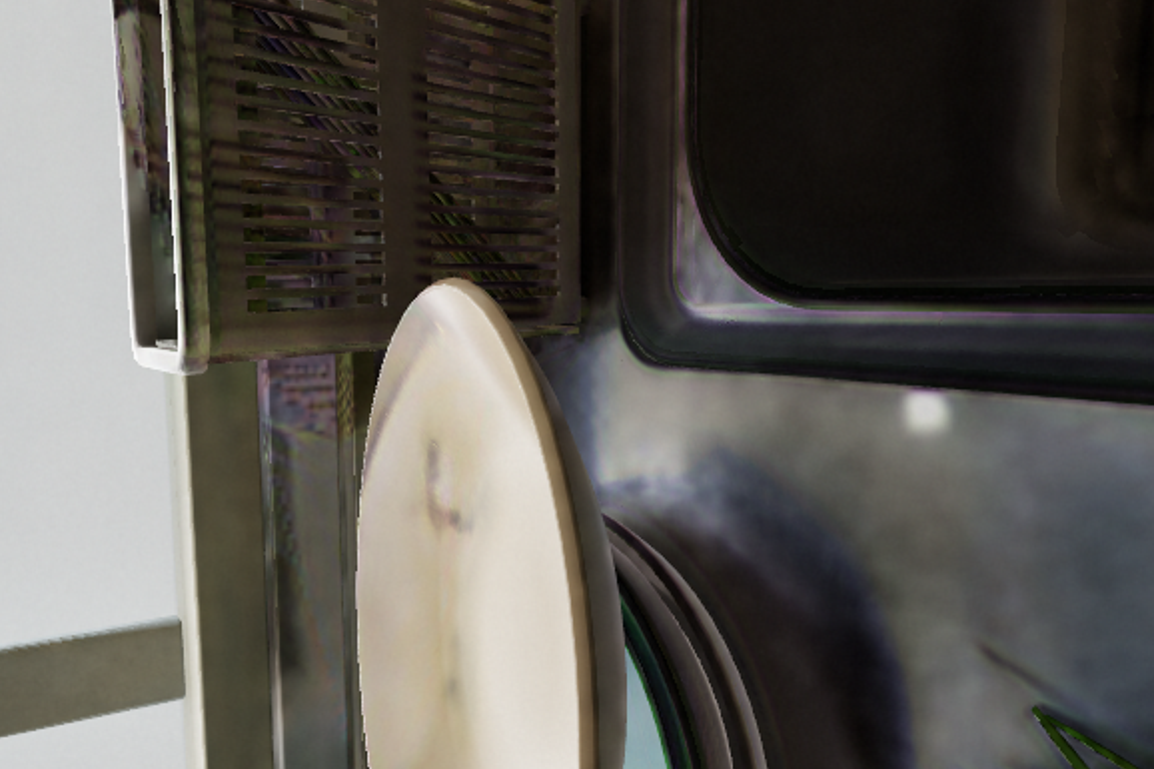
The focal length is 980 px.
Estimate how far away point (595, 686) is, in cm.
16.4
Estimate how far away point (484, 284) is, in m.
0.373
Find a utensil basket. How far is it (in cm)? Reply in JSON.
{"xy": [214, 222], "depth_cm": 31.1}
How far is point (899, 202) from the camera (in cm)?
41.3
